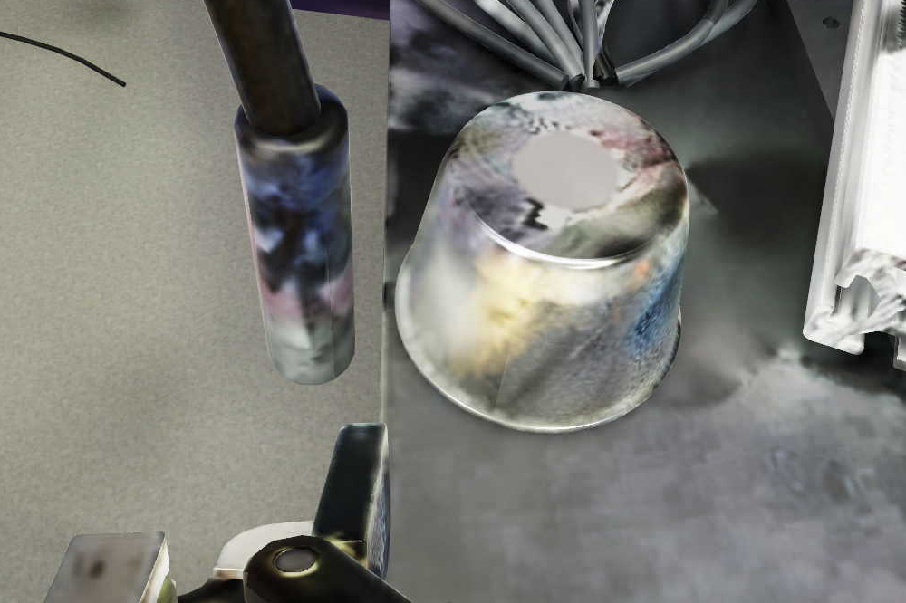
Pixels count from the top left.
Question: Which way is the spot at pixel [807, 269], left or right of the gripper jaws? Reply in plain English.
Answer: Right, as far as I can tell.

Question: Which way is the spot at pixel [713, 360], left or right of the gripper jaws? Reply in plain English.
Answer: Right, as far as I can tell.

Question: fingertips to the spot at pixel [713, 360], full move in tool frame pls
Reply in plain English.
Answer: In the end effector's frame, the offset from the fingertips to the spot at pixel [713, 360] is 3.7 centimetres to the right, 2.2 centimetres down and 9.7 centimetres forward.

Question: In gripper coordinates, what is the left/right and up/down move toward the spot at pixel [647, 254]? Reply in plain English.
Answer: To center the spot at pixel [647, 254] on the tool axis, the gripper moves 1.0 centimetres to the right and 1.9 centimetres up.

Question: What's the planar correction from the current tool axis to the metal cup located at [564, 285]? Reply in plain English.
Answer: Go 0.9 centimetres to the left and 1.2 centimetres up.

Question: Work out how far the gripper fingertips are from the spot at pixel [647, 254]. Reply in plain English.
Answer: Roughly 6.1 centimetres.

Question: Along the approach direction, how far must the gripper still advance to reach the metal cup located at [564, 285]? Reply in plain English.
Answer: Something like 5.3 centimetres.

